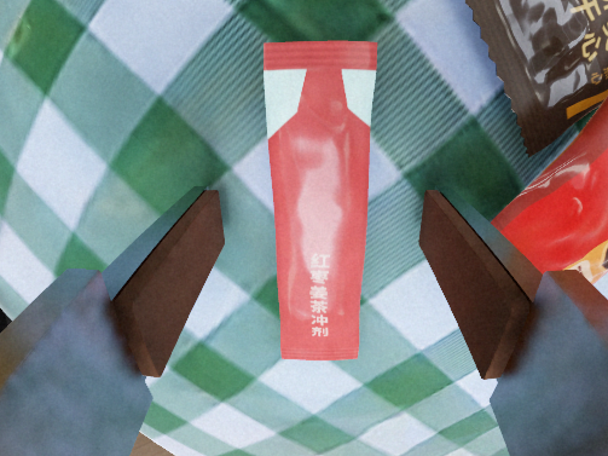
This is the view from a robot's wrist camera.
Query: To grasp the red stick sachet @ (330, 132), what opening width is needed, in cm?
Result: 2.3 centimetres
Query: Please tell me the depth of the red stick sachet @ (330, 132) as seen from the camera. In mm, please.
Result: 76 millimetres
